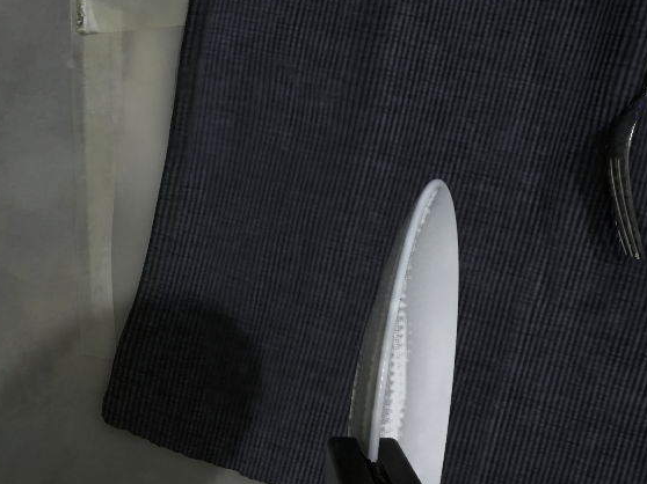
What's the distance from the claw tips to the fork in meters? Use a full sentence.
The distance from the fingertips to the fork is 0.237 m.
